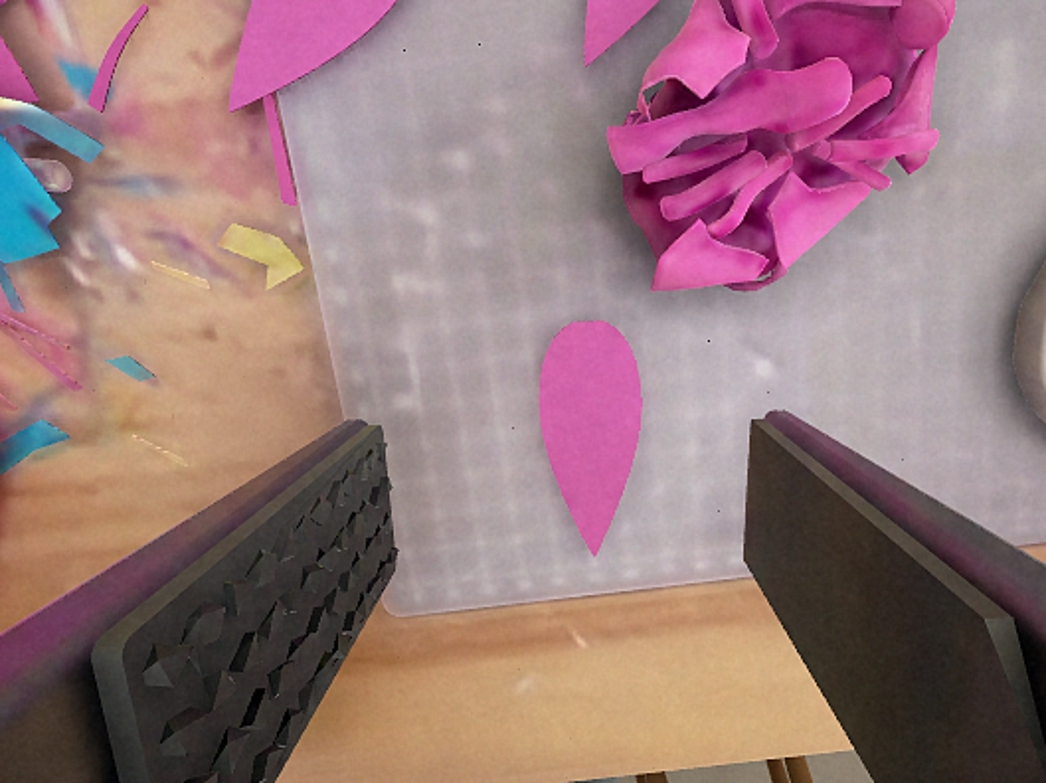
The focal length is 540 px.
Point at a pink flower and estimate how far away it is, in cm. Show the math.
Pixel: (772, 153)
Edge pixels: (607, 142), (937, 142)
Apparent size = 937 - 607 = 330 px
Real size ~ 6.0 cm
Distance = focal length * real size / apparent size = 540 * 6.0 / 330 = 9.8 cm
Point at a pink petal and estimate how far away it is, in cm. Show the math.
Pixel: (596, 410)
Edge pixels: (591, 320), (591, 553)
Apparent size = 553 - 320 = 233 px
Real size ~ 6.4 cm
Distance = focal length * real size / apparent size = 540 * 6.4 / 233 = 14.8 cm
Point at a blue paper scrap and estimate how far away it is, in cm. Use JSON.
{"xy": [2, 180], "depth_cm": 11.7}
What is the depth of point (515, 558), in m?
0.15
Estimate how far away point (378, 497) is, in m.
0.08
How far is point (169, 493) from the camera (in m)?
0.14
